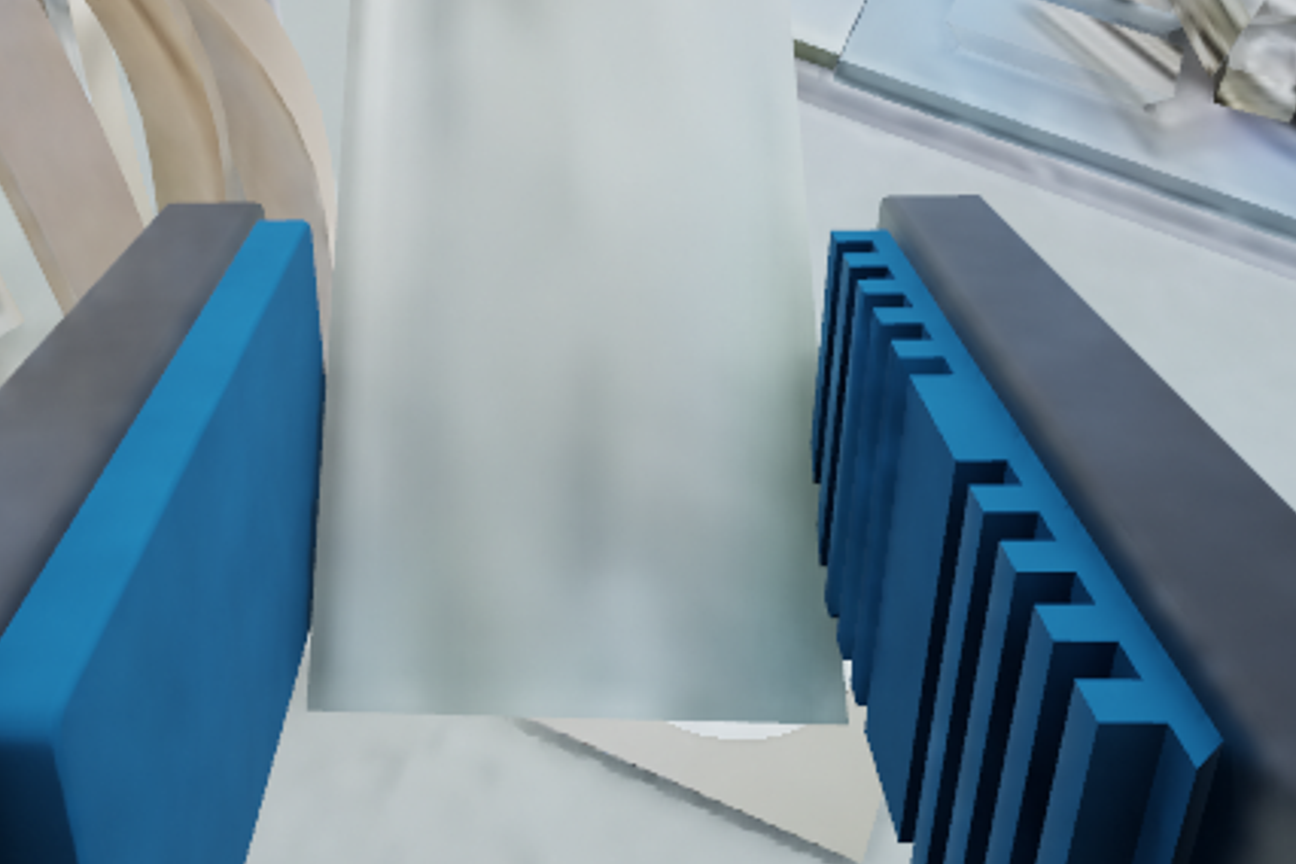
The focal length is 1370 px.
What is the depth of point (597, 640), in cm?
7.9
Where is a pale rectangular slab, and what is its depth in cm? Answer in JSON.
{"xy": [515, 415], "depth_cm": 8.3}
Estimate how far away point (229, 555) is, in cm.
6.0
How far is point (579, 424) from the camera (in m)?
0.084
